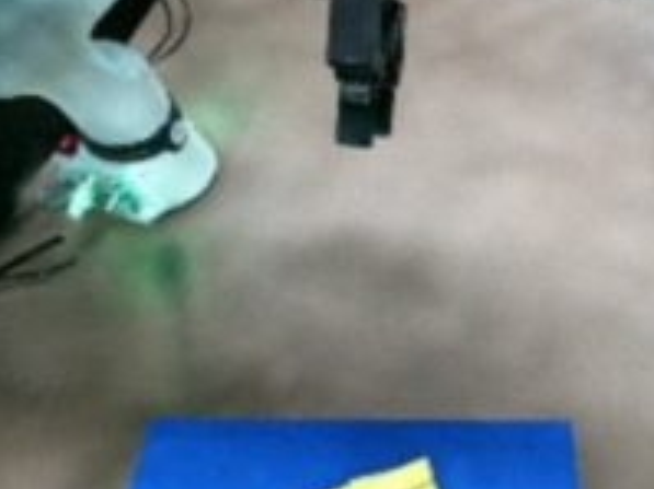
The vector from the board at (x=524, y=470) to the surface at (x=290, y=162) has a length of 58 cm.
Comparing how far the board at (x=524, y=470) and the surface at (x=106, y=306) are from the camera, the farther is the surface at (x=106, y=306).
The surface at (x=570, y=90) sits 84 cm from the camera.
